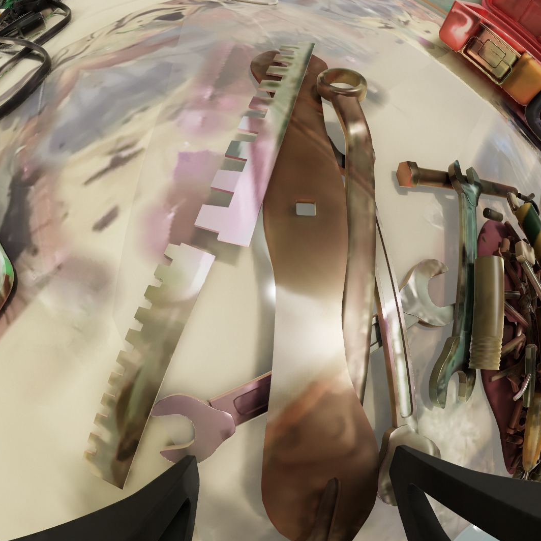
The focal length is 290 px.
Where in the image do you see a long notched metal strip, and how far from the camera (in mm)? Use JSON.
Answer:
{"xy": [266, 150], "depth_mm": 125}

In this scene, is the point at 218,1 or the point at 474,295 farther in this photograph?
the point at 218,1

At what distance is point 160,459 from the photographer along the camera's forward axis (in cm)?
9.5

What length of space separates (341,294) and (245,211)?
0.048 meters

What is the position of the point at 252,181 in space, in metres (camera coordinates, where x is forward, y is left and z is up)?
(0.118, 0.007, 0.037)

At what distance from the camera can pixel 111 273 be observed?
0.114 meters

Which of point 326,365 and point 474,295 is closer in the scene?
point 326,365

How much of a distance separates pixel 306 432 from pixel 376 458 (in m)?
0.027

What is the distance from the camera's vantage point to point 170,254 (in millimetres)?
118

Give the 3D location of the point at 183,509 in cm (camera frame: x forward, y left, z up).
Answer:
(6.3, 2.5, -7.1)

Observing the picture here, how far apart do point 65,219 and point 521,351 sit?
248mm

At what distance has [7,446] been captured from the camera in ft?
0.265

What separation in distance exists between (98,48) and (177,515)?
293 millimetres

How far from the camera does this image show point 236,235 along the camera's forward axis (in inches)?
4.27

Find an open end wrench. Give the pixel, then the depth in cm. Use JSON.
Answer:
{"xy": [452, 354], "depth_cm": 11.4}

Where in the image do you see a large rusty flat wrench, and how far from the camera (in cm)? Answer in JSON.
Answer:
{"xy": [307, 391], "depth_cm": 9.0}

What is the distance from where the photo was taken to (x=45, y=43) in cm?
16.0

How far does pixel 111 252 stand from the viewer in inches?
4.59

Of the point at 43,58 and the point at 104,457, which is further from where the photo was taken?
the point at 43,58

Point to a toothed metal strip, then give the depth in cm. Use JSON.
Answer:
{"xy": [137, 376], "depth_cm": 10.2}

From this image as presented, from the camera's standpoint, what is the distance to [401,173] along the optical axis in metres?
0.143
